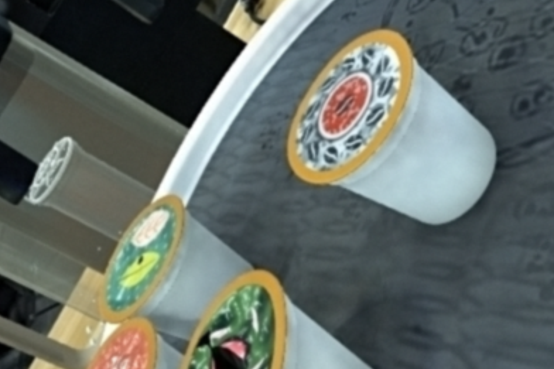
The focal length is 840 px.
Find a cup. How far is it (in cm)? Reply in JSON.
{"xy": [411, 126], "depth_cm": 22.5}
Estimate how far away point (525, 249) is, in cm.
21.7
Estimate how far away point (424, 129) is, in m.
0.227
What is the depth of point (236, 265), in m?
0.309
